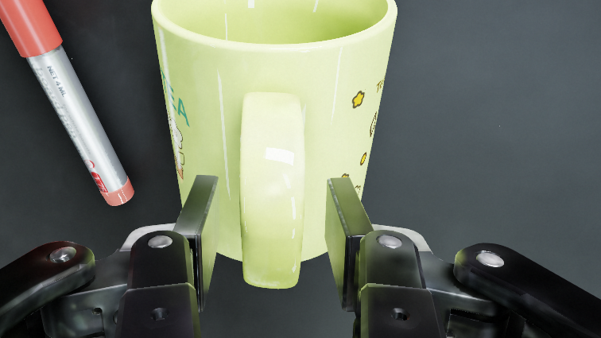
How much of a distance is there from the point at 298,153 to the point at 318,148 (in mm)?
33

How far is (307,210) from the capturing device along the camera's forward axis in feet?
0.568

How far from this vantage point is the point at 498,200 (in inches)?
11.52

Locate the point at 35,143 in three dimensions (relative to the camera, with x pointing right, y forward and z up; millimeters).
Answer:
(-143, 239, 14)

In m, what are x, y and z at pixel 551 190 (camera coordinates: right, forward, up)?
(0.149, 0.291, -0.013)

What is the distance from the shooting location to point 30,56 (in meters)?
0.191

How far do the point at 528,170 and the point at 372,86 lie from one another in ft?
0.543

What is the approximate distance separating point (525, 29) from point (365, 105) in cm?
11.6

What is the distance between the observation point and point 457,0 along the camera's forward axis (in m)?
0.215

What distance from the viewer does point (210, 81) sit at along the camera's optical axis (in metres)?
0.140

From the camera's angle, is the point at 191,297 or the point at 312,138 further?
the point at 312,138

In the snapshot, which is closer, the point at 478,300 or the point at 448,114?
the point at 478,300

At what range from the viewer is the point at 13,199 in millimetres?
260

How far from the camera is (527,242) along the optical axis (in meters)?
0.318

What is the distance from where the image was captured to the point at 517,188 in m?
0.288

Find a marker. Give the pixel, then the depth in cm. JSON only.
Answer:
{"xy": [83, 137], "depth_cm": 22.0}

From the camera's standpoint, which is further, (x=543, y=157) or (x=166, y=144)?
(x=543, y=157)

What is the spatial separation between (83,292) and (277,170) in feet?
0.180
